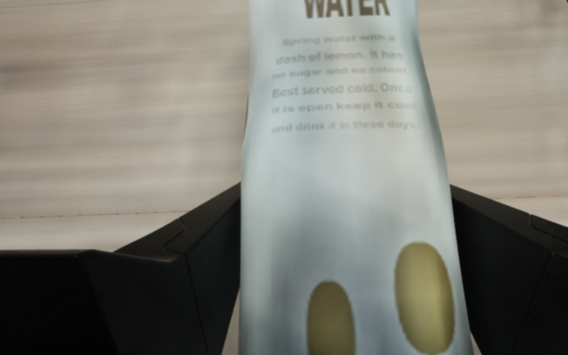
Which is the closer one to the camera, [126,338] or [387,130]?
[126,338]

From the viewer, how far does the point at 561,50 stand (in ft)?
0.614

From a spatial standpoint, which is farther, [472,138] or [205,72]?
[205,72]

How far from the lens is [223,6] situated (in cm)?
21.3

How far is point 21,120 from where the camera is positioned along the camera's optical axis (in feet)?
0.646

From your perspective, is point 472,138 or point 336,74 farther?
point 472,138

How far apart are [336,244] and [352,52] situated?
0.051m

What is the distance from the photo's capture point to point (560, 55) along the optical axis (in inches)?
7.34

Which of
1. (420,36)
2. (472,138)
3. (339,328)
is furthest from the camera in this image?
(420,36)

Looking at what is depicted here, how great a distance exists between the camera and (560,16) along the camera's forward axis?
0.194 metres

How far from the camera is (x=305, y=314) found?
66 millimetres

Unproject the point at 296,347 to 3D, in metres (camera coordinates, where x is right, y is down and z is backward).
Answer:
(0.003, 0.034, -0.065)

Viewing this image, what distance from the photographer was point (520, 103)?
0.588 ft

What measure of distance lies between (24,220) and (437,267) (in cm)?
20.9

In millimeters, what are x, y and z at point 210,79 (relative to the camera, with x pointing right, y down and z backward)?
(-45, -60, -197)

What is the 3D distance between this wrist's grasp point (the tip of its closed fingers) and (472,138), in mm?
114

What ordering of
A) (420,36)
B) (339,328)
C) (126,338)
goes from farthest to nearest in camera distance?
(420,36), (339,328), (126,338)

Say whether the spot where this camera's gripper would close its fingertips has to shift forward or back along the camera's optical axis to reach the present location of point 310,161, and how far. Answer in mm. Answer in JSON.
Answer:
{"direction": "back", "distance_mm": 33}

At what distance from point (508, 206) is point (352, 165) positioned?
38 millimetres

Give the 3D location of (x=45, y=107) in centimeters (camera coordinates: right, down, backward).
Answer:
(-14.8, -4.3, -19.9)

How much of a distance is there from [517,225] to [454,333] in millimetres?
26

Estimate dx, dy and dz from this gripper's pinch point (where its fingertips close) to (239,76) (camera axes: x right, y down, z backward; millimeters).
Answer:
(-42, -68, -88)

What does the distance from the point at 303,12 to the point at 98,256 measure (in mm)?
82

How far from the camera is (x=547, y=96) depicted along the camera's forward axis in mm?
180

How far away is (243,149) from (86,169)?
14.2cm

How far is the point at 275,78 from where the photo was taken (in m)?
0.086

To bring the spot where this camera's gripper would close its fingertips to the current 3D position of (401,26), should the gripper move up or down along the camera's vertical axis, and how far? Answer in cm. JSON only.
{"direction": "up", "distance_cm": 4.8}
